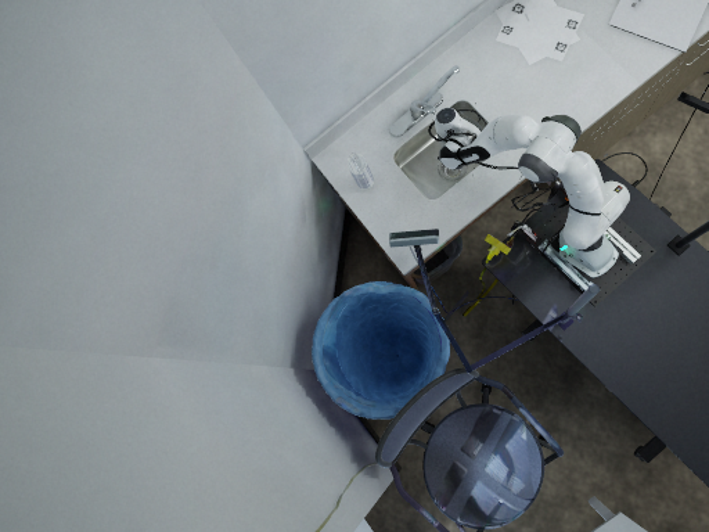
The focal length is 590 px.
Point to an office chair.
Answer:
(503, 468)

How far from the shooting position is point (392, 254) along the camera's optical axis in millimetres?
2297

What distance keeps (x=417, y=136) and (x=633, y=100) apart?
0.924m

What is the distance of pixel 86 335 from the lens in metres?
1.134

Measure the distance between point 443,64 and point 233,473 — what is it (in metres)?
1.796

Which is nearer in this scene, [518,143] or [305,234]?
[518,143]

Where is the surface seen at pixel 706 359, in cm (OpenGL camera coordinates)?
(128.3, -34.0, -215.1)

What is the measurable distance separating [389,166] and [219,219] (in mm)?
918

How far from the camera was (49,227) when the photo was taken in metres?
1.010

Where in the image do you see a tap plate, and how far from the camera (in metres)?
[406,122], 2.372 metres

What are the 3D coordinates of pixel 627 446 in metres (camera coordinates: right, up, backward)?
(1.294, -0.855, -2.797)

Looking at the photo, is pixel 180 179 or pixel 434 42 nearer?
pixel 180 179

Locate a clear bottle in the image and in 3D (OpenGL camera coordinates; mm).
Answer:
(362,175), at (28, 337, -2196)

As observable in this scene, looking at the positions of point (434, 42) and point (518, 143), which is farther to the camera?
point (434, 42)

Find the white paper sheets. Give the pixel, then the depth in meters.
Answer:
(526, 21), 2.372 meters

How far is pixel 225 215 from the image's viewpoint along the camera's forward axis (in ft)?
5.550

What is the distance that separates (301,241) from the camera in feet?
7.977

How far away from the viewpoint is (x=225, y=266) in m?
1.724

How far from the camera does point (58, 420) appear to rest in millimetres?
927

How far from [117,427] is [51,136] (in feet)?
1.693

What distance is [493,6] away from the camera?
93.37 inches
